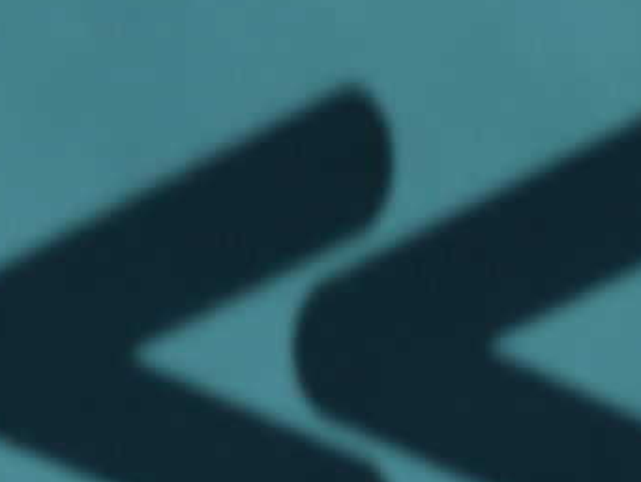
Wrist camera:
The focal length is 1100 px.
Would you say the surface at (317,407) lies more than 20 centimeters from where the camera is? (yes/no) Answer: no
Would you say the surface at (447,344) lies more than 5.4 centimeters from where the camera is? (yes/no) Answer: yes
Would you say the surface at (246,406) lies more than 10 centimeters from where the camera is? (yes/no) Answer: no
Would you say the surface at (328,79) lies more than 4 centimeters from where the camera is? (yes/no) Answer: yes
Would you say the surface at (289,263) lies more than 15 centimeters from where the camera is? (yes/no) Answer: no
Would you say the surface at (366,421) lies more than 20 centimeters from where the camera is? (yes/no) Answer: no
